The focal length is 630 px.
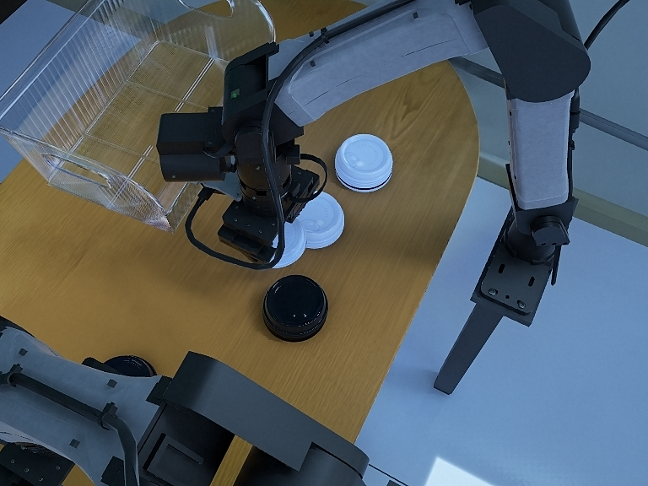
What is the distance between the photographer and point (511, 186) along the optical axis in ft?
2.371

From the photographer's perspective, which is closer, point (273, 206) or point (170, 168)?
point (170, 168)

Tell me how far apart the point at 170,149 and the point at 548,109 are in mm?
353

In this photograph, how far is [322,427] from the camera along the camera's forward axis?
0.325 m

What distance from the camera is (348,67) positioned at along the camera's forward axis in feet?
1.696

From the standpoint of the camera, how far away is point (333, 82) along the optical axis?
52.9 centimetres

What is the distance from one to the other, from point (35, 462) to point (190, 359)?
1.147 ft

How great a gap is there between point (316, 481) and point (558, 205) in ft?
1.603

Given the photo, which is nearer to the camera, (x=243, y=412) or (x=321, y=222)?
(x=243, y=412)

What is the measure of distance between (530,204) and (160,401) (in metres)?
0.508

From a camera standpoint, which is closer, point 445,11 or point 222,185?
point 445,11

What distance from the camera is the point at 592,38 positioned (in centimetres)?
54.0

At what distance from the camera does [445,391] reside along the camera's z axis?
1360mm

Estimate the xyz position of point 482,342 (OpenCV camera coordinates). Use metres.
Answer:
(0.274, 0.173, 1.092)

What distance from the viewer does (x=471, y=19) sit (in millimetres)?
467

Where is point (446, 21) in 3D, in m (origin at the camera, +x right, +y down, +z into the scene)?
(0.092, -0.166, 0.471)

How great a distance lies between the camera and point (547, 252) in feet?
2.620
